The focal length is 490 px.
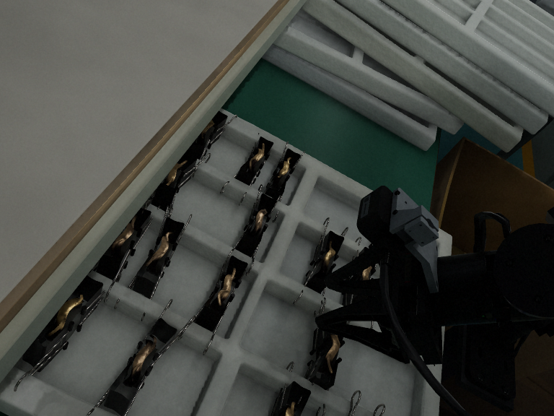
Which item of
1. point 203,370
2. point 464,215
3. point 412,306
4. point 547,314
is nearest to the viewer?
point 547,314

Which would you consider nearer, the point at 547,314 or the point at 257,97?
the point at 547,314

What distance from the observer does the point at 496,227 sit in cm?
118.2

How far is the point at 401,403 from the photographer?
544 millimetres

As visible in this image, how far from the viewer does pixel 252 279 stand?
55.8 cm

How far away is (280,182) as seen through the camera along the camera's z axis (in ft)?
2.120

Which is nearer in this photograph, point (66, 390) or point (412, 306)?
point (412, 306)

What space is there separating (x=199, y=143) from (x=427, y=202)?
1.342ft

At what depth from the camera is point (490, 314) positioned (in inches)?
14.66

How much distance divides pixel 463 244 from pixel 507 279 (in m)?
1.035

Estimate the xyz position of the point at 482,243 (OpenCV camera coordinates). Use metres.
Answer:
(0.167, 0.029, 0.395)

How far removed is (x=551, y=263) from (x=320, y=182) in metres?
0.426

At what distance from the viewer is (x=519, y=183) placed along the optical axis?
3.489 feet

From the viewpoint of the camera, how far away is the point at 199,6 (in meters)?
0.447

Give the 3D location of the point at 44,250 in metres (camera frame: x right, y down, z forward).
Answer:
(-0.117, 0.021, 0.249)

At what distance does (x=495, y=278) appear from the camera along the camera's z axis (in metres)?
0.304

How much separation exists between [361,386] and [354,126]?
0.492 meters
